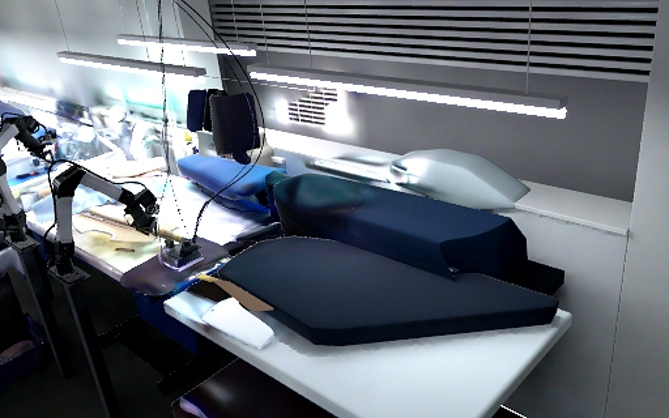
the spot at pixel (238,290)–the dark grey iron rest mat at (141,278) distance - 53 cm
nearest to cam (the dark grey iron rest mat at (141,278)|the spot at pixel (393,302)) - The spot at pixel (393,302)
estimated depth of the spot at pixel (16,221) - 273 cm
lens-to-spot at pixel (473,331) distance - 190 cm
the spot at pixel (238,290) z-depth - 211 cm
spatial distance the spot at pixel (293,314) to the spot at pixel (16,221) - 156 cm
